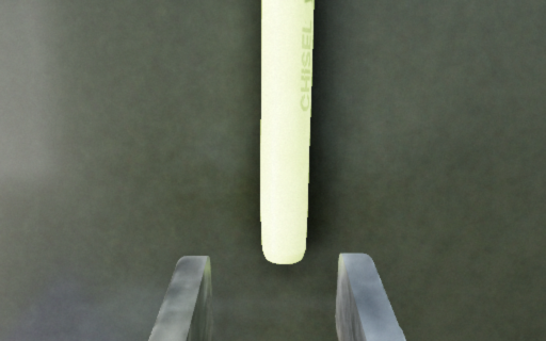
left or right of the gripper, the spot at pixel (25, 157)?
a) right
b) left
b

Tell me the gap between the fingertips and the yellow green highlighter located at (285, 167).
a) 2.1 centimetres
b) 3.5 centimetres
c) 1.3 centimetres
b

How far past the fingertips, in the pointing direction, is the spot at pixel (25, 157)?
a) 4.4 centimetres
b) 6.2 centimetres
a

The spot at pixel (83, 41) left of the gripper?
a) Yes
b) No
a

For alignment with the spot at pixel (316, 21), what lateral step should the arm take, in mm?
Right by 12 millimetres.

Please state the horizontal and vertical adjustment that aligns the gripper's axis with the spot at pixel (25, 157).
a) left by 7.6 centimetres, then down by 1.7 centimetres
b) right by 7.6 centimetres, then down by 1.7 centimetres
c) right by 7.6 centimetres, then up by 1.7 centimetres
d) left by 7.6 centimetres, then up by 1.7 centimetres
d

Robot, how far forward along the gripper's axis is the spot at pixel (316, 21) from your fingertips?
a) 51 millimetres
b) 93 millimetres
a

